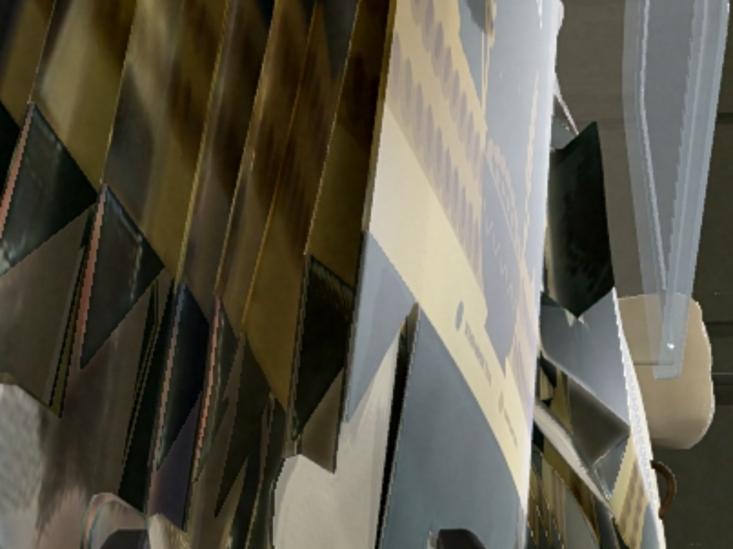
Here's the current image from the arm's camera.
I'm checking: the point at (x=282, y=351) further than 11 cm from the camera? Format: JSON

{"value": true}

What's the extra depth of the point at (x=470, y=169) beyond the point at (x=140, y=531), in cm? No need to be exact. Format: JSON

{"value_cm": 8}

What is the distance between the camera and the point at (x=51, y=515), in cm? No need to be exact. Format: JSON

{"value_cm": 12}

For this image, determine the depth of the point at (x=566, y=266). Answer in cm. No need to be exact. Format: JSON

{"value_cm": 36}

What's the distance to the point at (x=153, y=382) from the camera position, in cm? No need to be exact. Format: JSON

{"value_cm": 15}

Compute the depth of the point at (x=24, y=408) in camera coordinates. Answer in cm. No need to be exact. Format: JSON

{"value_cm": 12}

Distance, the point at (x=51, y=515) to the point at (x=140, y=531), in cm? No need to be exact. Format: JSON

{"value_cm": 2}

